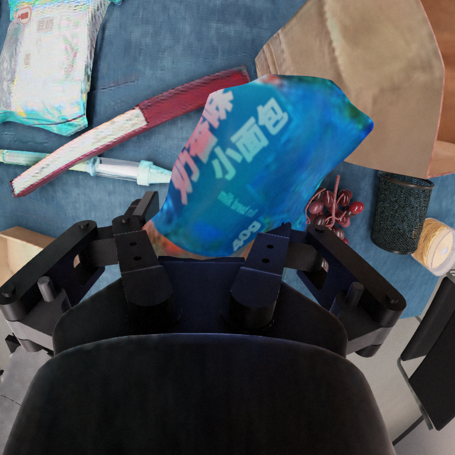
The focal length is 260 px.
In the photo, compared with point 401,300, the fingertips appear higher.
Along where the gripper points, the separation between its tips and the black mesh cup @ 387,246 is 0.11m.
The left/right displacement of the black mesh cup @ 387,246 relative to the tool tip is 0.26m right.
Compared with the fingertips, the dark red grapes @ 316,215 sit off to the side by 0.15m right.
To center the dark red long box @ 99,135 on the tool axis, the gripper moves 0.12m left and 0.03m up.
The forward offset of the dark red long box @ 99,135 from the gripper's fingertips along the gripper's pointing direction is 0.15m.
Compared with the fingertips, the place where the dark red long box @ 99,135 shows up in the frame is higher.
